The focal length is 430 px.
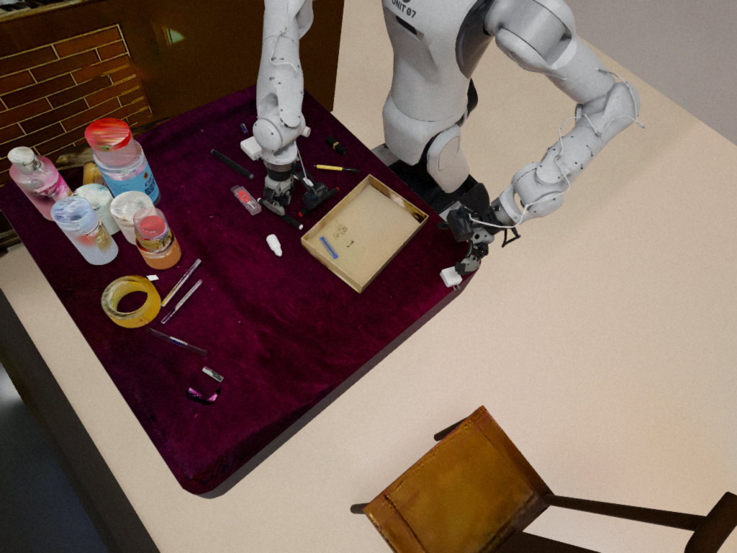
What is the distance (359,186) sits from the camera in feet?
4.015

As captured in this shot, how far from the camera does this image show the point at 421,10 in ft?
2.959

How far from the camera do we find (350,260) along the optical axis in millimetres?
1135

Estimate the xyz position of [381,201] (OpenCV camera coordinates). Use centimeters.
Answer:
(3.9, -21.8, 124.8)

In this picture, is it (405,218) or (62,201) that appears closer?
(62,201)

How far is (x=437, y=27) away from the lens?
91.1 centimetres

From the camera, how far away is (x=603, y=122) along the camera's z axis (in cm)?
95.4

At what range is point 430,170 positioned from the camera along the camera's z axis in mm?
1407

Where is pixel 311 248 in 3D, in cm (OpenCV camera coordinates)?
(-14.8, -7.2, 110.3)

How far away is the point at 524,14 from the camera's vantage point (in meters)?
0.838

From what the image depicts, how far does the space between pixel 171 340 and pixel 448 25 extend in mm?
909

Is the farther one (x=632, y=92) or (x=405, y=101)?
(x=405, y=101)

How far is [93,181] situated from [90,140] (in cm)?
19.5

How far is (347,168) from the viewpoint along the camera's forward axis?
128.0cm

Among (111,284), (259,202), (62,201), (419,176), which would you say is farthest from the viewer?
(419,176)

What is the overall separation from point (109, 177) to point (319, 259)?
52.1cm

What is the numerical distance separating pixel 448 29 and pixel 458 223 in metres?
0.414

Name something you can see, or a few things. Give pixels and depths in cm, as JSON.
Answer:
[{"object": "orange jar", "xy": [160, 260], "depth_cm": 100.0}, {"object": "yellow tape roll", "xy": [109, 297], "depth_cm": 93.7}, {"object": "pale cylindrical container", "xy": [91, 227], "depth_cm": 91.4}, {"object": "shallow rectangular tray", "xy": [363, 223], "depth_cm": 120.0}]
